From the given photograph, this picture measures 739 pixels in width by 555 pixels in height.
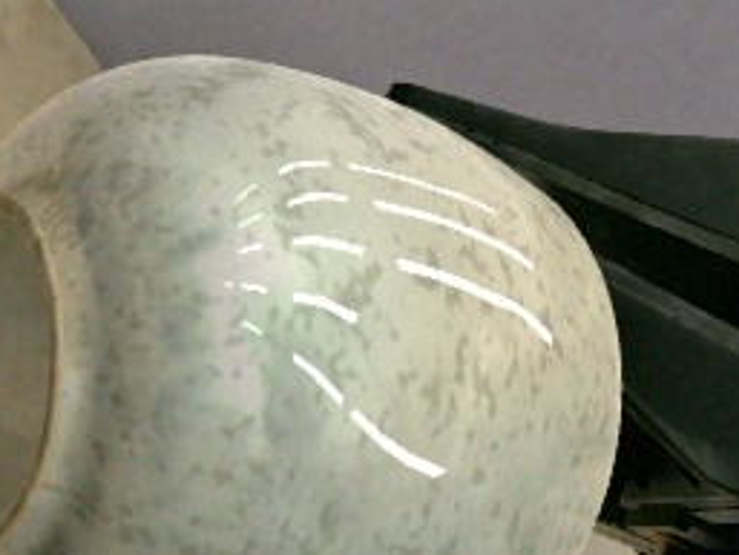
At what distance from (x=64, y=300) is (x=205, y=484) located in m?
0.031

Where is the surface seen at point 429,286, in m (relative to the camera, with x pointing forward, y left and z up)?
(0.252, -0.008, -0.001)

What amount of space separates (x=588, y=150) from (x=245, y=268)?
0.080 meters

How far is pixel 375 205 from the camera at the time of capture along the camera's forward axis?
253mm

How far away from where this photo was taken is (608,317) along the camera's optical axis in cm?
28.5

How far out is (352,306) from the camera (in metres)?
0.244

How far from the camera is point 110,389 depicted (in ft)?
0.794

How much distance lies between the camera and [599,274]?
28.9 cm

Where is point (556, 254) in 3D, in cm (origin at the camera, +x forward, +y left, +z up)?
(27.8, -2.7, 0.3)

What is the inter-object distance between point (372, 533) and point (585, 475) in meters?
0.043

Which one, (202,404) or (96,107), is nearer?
(202,404)

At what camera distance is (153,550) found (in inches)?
9.52

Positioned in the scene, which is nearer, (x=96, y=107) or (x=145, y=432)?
(x=145, y=432)

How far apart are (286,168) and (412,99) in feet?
0.180

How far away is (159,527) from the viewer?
24.1cm

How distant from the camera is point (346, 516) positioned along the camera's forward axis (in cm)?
24.4
